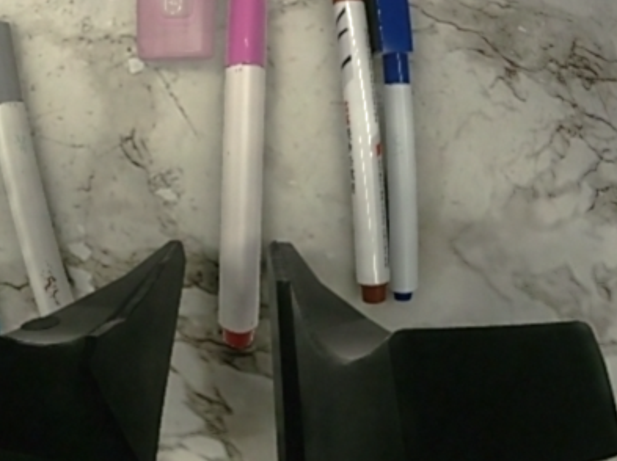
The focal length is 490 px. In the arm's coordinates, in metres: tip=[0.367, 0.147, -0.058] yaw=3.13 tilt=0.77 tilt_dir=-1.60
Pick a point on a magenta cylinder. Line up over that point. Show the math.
Magenta cylinder: at (237, 46)
Going straight down, the gripper lands at: (229, 228)
Gap right in the image: about 0.001 m
Gap up in the image: about 0.057 m
Image right, in the arm's axes = (cos(yaw), sin(yaw)) = (cos(3.13), sin(3.13)) = (-1.000, 0.012)
Image up, in the arm's axes = (-sin(yaw), cos(yaw)) = (-0.012, -1.000)
Move = gap right * image right + gap up * image up = 0.001 * (-1.000, 0.012) + 0.057 * (-0.012, -1.000) = (-0.002, -0.057) m
New position = tip + move = (0.367, 0.147) + (-0.002, -0.057) = (0.365, 0.090) m
Distance to move = sqrt((-0.002)^2 + (-0.057)^2) = 0.057 m
Lined up before the move (within 0.02 m)? 0.057 >= 0.02, so no
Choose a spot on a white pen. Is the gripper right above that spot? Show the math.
White pen: at (244, 107)
Going straight down, the gripper lands at: (229, 228)
Gap right in the image: about 0.004 m
Gap up in the image: about 0.038 m
Image right, in the arm's axes = (cos(yaw), sin(yaw)) = (cos(3.13), sin(3.13)) = (-1.000, 0.012)
Image up, in the arm's axes = (-sin(yaw), cos(yaw)) = (-0.012, -1.000)
Move = gap right * image right + gap up * image up = 0.004 * (-1.000, 0.012) + 0.038 * (-0.012, -1.000) = (-0.004, -0.038) m
New position = tip + move = (0.367, 0.147) + (-0.004, -0.038) = (0.363, 0.109) m
Distance to move = sqrt((-0.004)^2 + (-0.038)^2) = 0.038 m
Lined up (within 0.02 m)? 0.038 >= 0.02, so no
